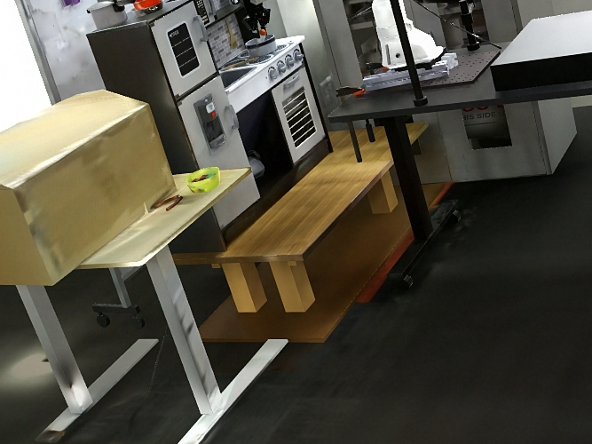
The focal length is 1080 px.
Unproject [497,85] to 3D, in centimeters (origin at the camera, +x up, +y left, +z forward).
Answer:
(44.2, -65.4, 351.6)

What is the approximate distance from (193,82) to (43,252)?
1002 mm

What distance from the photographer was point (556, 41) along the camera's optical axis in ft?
11.592

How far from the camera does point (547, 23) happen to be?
3.757 metres

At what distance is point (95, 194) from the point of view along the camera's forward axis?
3351 millimetres

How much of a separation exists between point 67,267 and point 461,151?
2.155 m

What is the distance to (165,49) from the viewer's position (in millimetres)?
3769

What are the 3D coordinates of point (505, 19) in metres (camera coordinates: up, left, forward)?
(0.830, -0.860, 4.449)

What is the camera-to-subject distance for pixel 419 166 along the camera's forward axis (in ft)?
16.192

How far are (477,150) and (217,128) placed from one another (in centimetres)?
132.9

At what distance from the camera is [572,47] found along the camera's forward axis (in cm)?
342.6

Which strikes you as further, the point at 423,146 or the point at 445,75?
the point at 423,146

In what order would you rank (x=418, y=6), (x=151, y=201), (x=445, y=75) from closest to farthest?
(x=151, y=201), (x=445, y=75), (x=418, y=6)

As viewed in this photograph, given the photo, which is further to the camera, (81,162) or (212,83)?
(212,83)

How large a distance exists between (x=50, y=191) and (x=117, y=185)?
0.932ft

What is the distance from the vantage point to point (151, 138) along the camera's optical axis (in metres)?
3.568

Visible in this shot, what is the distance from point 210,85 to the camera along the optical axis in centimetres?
396.2
